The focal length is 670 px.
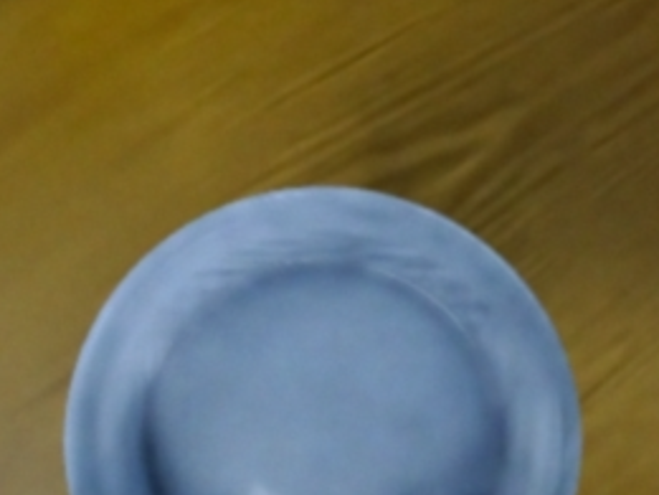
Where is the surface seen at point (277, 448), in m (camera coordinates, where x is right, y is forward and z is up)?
(-0.009, 0.112, -0.035)

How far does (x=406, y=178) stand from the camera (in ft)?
0.658

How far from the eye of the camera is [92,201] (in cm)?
19.9

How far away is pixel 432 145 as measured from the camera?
202 millimetres

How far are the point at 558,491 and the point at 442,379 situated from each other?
0.028 metres

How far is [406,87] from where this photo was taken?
20.5 cm

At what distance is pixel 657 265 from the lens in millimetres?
197

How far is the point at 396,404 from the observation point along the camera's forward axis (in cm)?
11.3

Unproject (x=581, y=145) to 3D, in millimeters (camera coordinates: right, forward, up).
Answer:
(80, 203, 34)

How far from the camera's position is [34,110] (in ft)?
0.670

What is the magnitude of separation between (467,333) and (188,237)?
0.168 feet

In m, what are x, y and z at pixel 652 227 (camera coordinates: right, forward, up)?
(0.104, 0.199, 0.009)

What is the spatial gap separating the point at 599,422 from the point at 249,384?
0.127 meters

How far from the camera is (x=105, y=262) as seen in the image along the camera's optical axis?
196mm

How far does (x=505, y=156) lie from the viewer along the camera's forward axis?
202 millimetres
